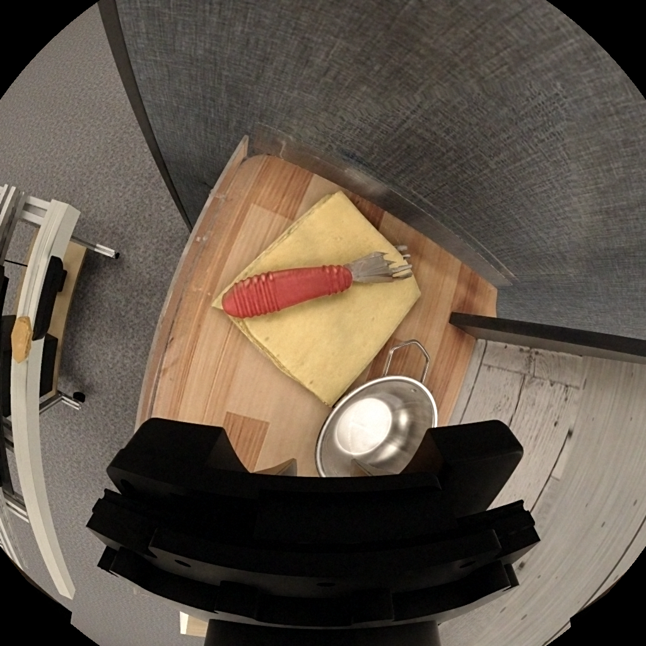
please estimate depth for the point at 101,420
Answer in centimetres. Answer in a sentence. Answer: The camera sees the point at 101,420 at a depth of 60.0 cm.
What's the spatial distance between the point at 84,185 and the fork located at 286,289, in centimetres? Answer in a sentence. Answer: The real-world distance between the point at 84,185 and the fork located at 286,289 is approximately 90.5 cm.
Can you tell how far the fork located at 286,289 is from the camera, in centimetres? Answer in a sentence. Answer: From where the picture was taken, the fork located at 286,289 is about 15.2 cm away.
